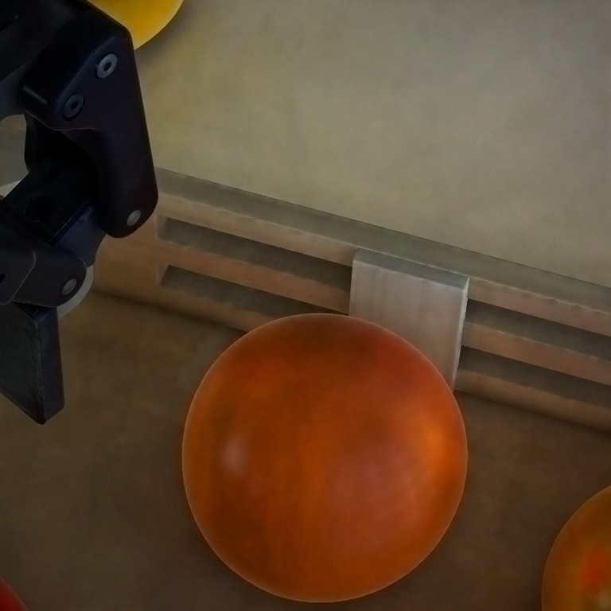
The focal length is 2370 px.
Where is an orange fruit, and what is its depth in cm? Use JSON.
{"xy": [309, 415], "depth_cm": 55.8}
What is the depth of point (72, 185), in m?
0.47
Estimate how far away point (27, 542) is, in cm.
62.0
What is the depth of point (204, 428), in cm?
57.3
